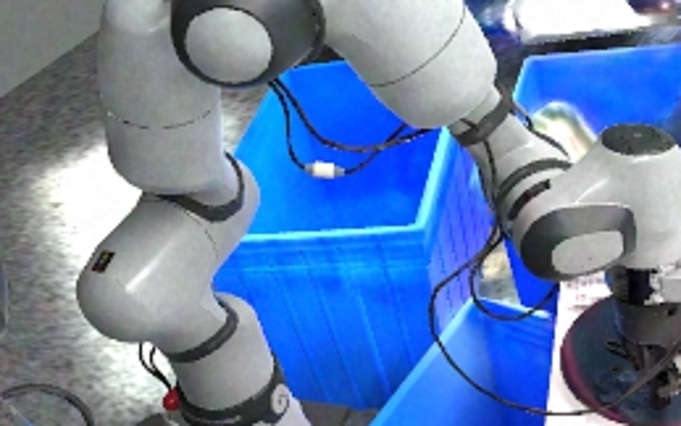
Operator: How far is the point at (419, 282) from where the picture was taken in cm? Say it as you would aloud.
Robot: two hundred eight centimetres
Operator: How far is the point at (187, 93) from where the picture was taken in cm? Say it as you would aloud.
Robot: ninety-two centimetres
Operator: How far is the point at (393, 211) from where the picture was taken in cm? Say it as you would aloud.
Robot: two hundred eighty-eight centimetres
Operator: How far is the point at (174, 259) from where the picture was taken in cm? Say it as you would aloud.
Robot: one hundred two centimetres
